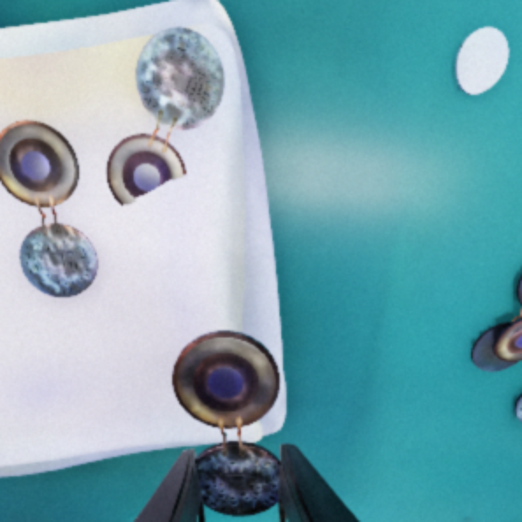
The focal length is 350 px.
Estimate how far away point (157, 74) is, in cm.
9.6
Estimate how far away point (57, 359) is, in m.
0.132
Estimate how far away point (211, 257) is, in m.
0.114
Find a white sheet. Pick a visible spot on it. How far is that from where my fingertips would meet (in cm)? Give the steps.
Where the fingertips would meet: pixel (236, 470), depth ≈ 9.2 cm
White sheet: pixel (36, 382), depth ≈ 13.5 cm
Forward = object depth - fingertip depth = 13.5 - 9.2 = 4.3 cm
Right of the fingertips ≈ -7.6 cm
Down from the fingertips ≈ -1.2 cm
Straight-line distance = sqrt(forward^2 + right^2 + down^2) = sqrt(4.3^2 + (-7.6)^2 + (-1.2)^2) = 8.8 cm
